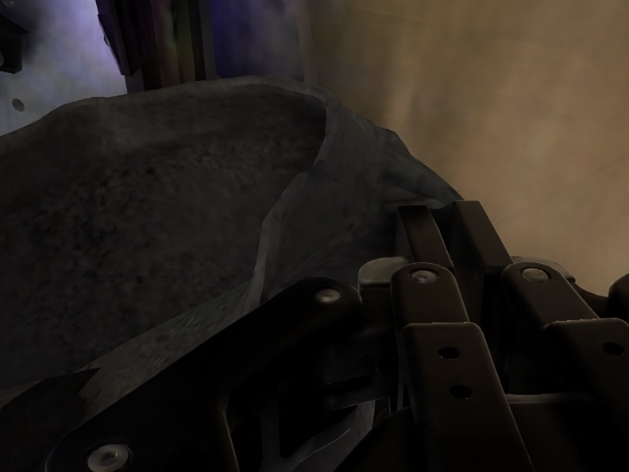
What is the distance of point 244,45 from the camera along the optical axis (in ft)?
0.689

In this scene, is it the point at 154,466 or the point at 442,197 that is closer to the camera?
the point at 154,466

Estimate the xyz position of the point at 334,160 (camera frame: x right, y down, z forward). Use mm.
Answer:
(4, -16, 142)

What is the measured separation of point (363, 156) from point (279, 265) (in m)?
0.034

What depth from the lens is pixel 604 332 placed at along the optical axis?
0.327 feet

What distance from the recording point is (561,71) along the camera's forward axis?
189mm

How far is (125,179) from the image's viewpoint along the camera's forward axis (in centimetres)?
20.0

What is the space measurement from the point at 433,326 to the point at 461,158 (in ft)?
0.413

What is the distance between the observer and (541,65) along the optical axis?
19.0 centimetres

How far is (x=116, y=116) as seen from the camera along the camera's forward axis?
18.7 cm

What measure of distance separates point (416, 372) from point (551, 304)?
0.035 m

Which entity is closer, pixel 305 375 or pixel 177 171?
pixel 305 375

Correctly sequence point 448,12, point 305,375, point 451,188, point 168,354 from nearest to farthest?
point 305,375, point 168,354, point 451,188, point 448,12

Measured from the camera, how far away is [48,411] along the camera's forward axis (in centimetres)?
13.9

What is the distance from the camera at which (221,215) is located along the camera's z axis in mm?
204

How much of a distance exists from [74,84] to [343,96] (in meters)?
0.098

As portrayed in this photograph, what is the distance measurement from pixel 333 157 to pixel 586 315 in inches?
2.30

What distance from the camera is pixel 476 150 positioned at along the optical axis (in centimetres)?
21.4

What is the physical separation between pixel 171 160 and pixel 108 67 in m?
0.058

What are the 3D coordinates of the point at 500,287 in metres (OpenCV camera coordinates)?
(0.035, 0.010, 0.127)

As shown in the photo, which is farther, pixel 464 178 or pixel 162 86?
pixel 464 178

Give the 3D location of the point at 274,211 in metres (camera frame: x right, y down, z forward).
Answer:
(-0.008, -0.005, 0.131)

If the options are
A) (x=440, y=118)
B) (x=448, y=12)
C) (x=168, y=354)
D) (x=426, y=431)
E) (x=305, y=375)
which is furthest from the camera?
(x=440, y=118)
